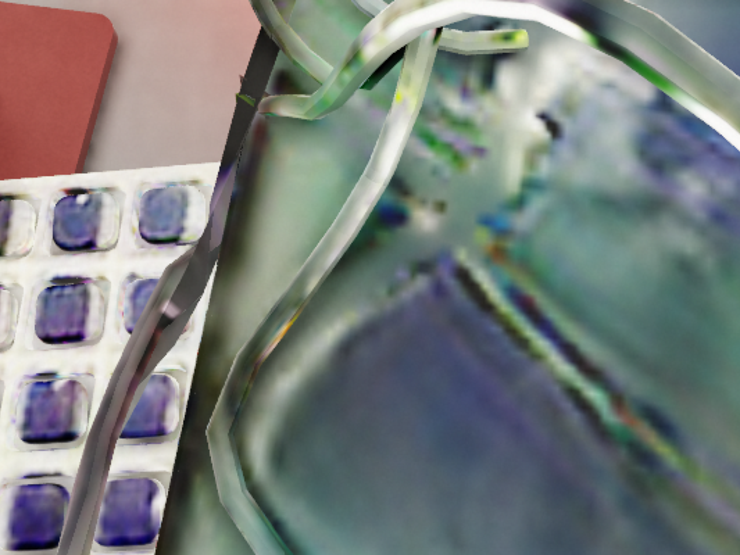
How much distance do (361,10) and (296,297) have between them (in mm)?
77

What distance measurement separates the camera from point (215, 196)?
19.2 cm

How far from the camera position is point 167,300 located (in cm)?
18.4

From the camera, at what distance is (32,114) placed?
1057mm

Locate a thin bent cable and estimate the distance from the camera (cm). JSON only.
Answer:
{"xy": [249, 512], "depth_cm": 16.6}

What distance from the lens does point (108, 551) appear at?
49.7 cm

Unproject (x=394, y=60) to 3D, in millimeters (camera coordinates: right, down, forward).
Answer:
(5, -47, 174)

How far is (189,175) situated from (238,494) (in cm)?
41.6

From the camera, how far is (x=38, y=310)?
1.754 ft

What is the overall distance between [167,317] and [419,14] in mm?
91

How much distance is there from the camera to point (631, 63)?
4.26 inches

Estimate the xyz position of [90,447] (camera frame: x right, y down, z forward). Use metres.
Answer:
(-0.059, 0.036, 0.169)

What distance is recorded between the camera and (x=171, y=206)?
54.8cm

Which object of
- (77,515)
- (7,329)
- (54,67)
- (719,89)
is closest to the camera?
(719,89)

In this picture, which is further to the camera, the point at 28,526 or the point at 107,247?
the point at 107,247

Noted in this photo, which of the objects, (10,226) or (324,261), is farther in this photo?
(10,226)

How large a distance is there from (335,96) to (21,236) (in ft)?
1.439

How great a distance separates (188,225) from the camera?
0.543 metres
